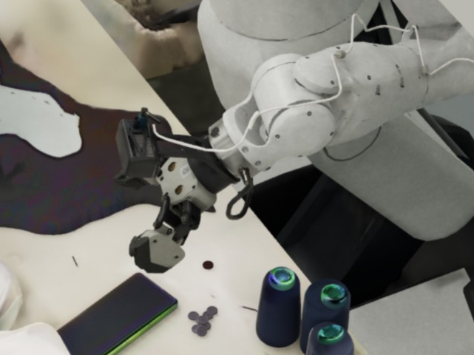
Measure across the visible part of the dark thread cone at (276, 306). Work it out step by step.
Actual span ≈ 5.4 cm
Opposite edges: (258, 306), (300, 306)
Span in pixels = 300 − 258 = 42 px
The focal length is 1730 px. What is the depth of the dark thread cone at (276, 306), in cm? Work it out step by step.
Depth = focal length × actual span ÷ span in pixels = 1730 × 5.4 ÷ 42 = 222.4 cm
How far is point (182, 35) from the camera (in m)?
3.189
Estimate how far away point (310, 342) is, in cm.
209.0
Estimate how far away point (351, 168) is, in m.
2.491
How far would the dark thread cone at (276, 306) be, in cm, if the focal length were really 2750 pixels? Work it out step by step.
Depth = focal length × actual span ÷ span in pixels = 2750 × 5.4 ÷ 42 = 353.6 cm
